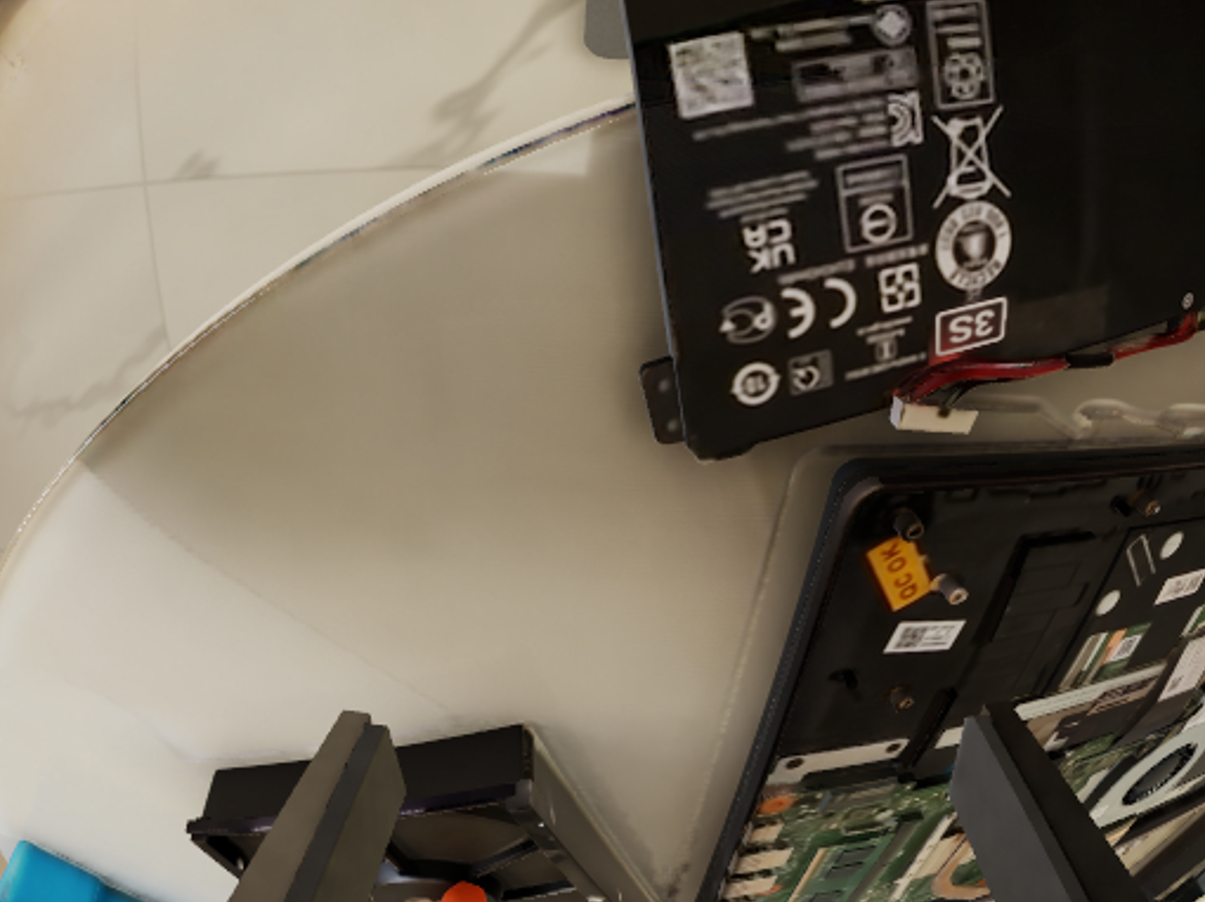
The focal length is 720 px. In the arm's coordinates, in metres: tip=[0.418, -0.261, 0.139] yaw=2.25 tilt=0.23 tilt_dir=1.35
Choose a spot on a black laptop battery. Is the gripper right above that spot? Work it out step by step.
Black laptop battery: at (785, 126)
Where the gripper would land: (627, 521)
Error right in the image ≈ 0.024 m
Error up in the image ≈ 0.076 m
Image right, in the arm's axes = (cos(yaw), sin(yaw)) = (cos(2.25), sin(2.25)) = (-0.628, 0.778)
Image up, in the arm's axes = (-sin(yaw), cos(yaw)) = (-0.778, -0.628)
Move = error right × image right + error up × image up = 0.024 × (-0.628, 0.778) + 0.076 × (-0.778, -0.628) = (-0.074, -0.029) m
New position = tip + move = (0.418, -0.261) + (-0.074, -0.029) = (0.344, -0.290) m
Length of the move = √((-0.074)² + (-0.029)²) = 0.079 m
Lined up (within 0.02 m)? 0.079 ≥ 0.02, so no
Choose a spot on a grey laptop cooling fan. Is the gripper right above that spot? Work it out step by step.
Grey laptop cooling fan: at (1158, 766)
Where the gripper would land: (627, 521)
Error right in the image ≈ 0.226 m
Error up in the image ≈ -0.164 m
Image right, in the arm's axes = (cos(yaw), sin(yaw)) = (cos(2.25), sin(2.25)) = (-0.628, 0.778)
Image up, in the arm's axes = (-sin(yaw), cos(yaw)) = (-0.778, -0.628)
Move = error right × image right + error up × image up = 0.226 × (-0.628, 0.778) + (-0.164) × (-0.778, -0.628) = (-0.014, 0.279) m
New position = tip + move = (0.418, -0.261) + (-0.014, 0.279) = (0.404, 0.018) m
Length of the move = √((-0.014)² + 0.279²) = 0.279 m
Lined up (within 0.02 m)? 0.279 ≥ 0.02, so no
